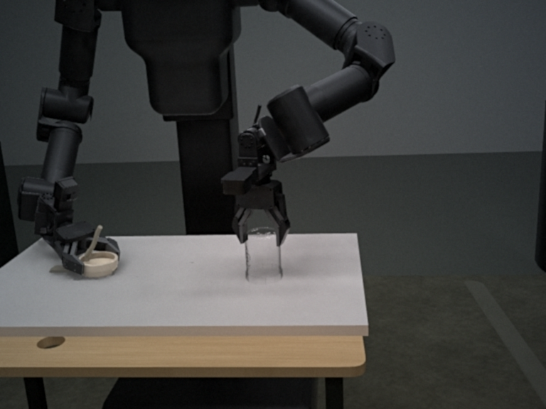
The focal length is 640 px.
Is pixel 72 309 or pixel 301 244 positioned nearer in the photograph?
pixel 72 309

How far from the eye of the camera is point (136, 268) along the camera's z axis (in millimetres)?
1394

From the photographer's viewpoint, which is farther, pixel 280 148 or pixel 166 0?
pixel 166 0

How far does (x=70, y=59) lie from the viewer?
1.57 m

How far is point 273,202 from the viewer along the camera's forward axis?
1.22 meters

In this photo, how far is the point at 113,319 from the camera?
3.770 feet

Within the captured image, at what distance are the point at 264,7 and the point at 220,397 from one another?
1005 mm

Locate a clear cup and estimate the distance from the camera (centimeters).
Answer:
(265,249), 125.4 centimeters

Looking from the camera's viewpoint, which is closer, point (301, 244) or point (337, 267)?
point (337, 267)

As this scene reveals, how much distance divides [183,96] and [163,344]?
0.66 m

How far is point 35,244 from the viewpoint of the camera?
5.193 ft

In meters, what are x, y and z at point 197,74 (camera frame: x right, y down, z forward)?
(-0.176, -0.307, 1.501)

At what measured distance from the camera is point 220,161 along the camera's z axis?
174.6 cm

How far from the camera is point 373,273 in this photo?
3.06 metres

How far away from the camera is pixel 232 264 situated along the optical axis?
138.7 centimetres

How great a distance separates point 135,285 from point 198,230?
52.4cm

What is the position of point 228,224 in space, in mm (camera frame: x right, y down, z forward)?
(-125, 57, 1795)

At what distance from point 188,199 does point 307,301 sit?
69.9 centimetres
